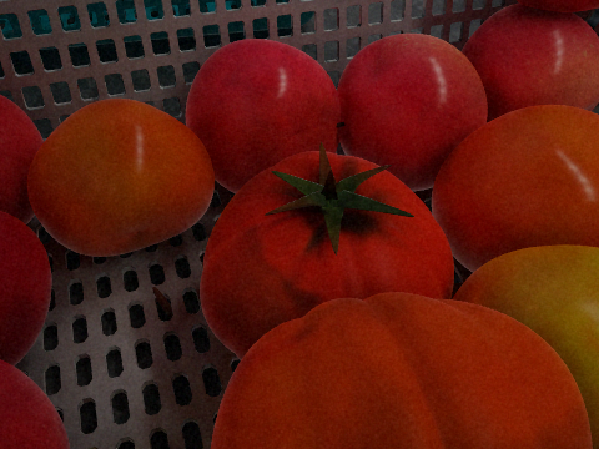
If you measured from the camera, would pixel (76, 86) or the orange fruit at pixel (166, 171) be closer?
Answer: The orange fruit at pixel (166, 171)
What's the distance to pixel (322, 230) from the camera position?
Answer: 14.7 centimeters
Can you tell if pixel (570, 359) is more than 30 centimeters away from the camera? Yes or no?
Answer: No
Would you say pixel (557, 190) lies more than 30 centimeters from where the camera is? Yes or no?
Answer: No
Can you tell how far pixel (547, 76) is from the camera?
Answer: 21.4 centimeters
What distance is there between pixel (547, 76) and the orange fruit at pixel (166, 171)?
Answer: 14.7 centimeters
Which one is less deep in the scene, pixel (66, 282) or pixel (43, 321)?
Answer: Pixel (43, 321)
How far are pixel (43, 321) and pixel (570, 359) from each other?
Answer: 14.3 centimeters
